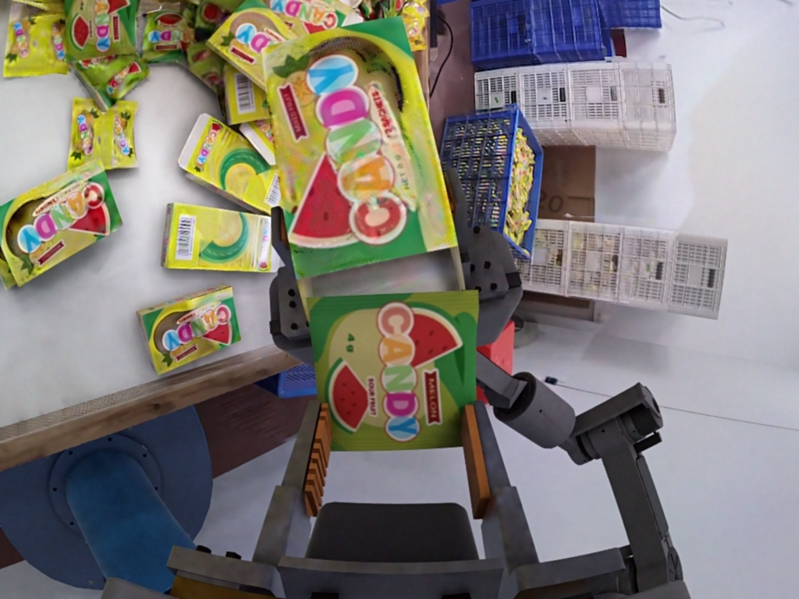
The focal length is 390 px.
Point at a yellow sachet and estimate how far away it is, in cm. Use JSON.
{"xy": [118, 142], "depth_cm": 23.7}
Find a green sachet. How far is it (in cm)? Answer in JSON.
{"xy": [388, 374], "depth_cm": 12.9}
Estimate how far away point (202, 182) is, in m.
0.31
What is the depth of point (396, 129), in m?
0.12
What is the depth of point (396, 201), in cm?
12.5
